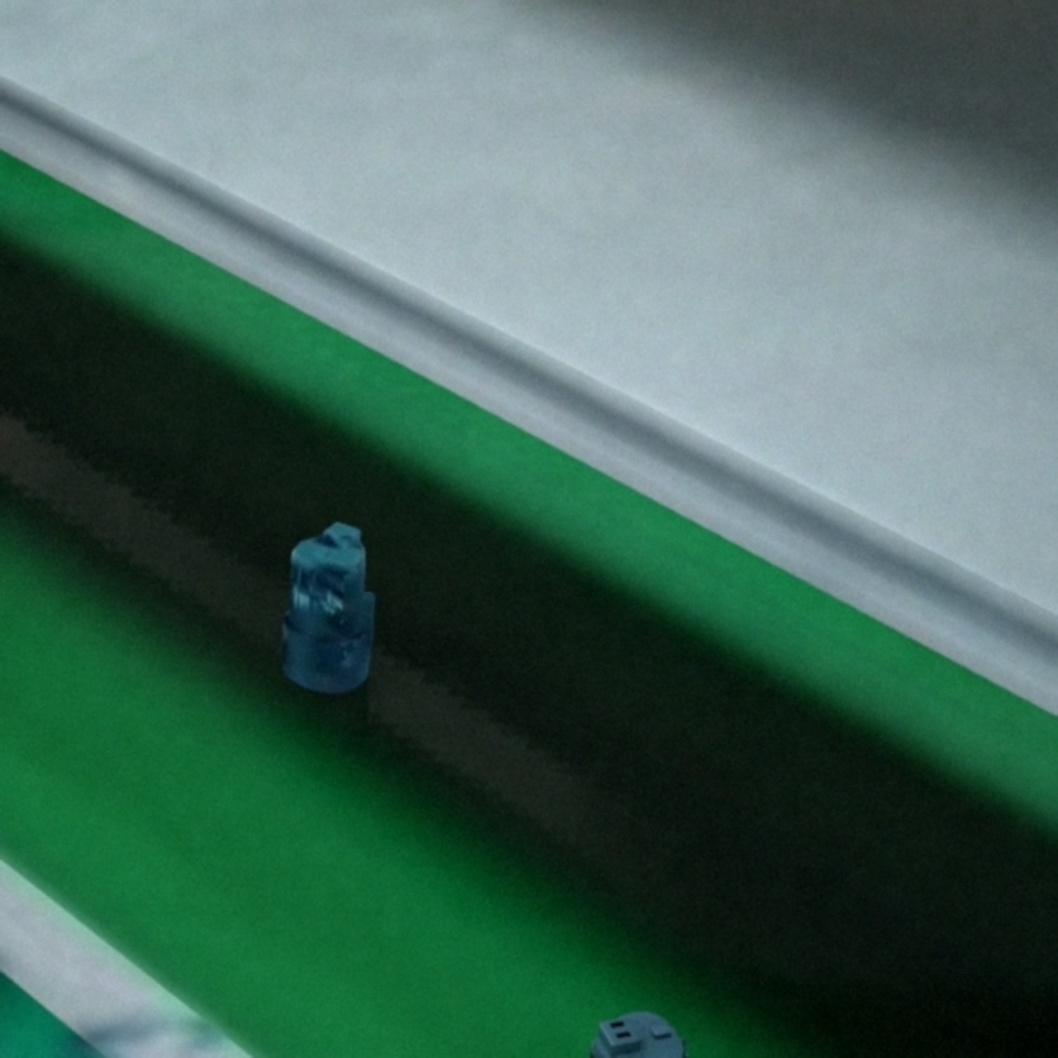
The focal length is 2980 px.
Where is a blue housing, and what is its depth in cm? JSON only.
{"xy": [341, 625], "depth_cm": 148.1}
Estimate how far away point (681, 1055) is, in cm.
115.5
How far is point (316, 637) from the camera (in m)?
1.485
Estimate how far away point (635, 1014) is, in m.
1.175
